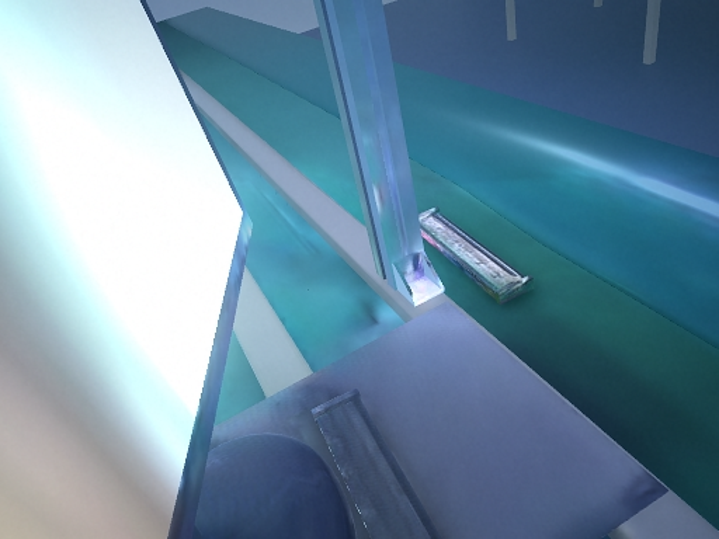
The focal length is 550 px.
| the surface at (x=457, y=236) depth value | 0.617 m |
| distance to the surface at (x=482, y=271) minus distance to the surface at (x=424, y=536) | 0.229 m |
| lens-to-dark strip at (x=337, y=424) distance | 0.409 m |
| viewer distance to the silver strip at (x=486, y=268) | 0.558 m |
